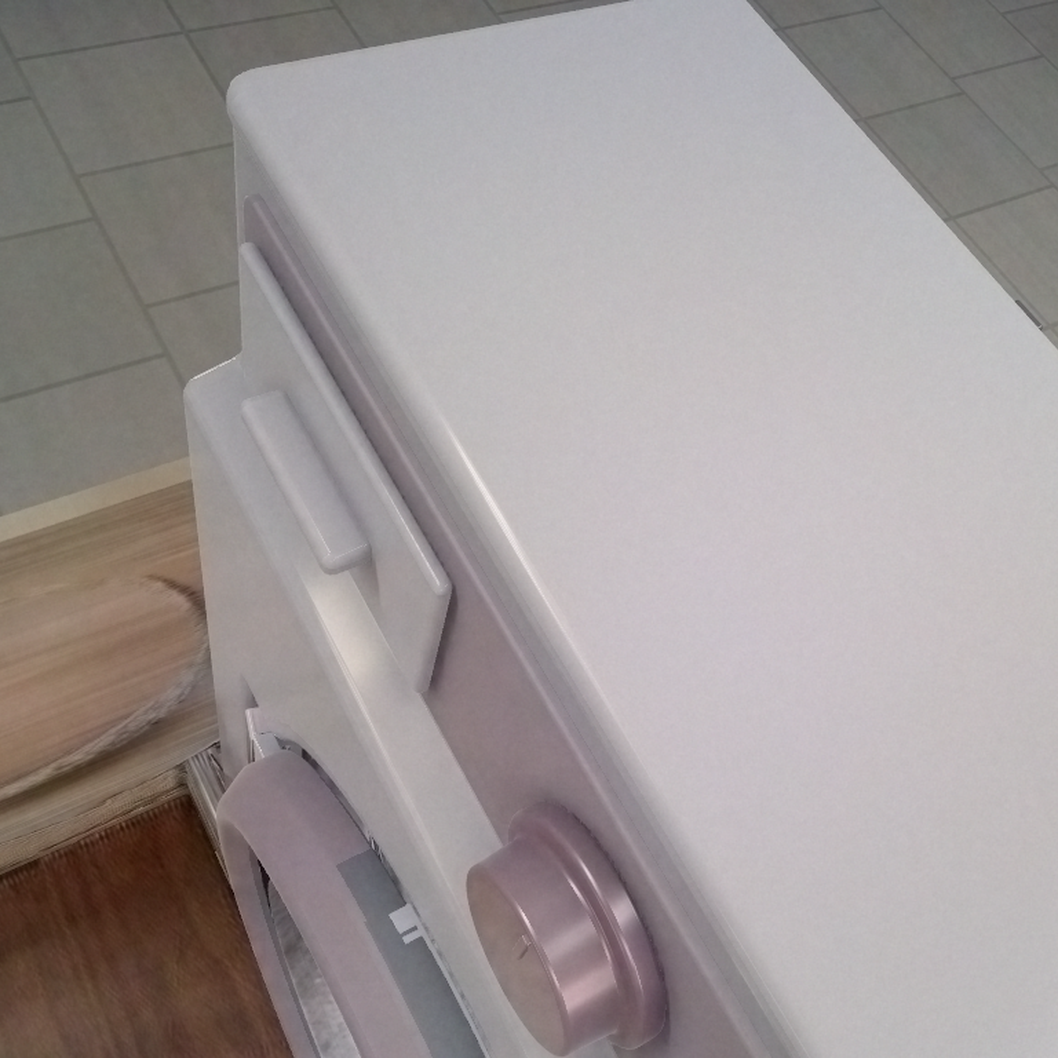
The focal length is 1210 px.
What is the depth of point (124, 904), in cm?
61.9
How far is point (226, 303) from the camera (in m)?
1.941
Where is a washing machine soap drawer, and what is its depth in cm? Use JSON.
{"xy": [416, 595], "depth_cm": 25.1}
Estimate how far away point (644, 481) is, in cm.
22.9
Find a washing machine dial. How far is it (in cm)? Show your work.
Location: (550, 938)
Endpoints: (508, 826), (617, 1045)
Apparent size = √((617 - 508)² + (1045 - 826)²) = 245 px
Physical size ≈ 4.6 cm
Distance = focal length × physical size / apparent size = 1210 × 4.6 / 245 = 22.7 cm
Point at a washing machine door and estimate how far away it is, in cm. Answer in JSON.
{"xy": [331, 883], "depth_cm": 32.7}
